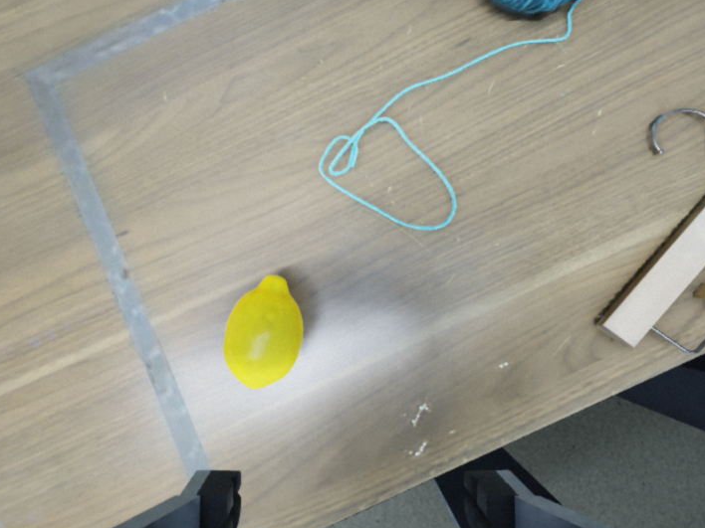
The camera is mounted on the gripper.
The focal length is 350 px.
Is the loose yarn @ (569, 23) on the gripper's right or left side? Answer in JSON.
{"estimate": "right"}

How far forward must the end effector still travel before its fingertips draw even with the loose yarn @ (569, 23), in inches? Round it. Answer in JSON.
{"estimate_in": 7}

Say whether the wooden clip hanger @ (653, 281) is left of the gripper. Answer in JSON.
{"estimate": false}

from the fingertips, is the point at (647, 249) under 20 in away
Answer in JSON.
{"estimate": true}

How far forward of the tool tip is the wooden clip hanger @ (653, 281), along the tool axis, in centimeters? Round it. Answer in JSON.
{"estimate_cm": 16}

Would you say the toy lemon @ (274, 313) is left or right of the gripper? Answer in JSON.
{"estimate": "left"}

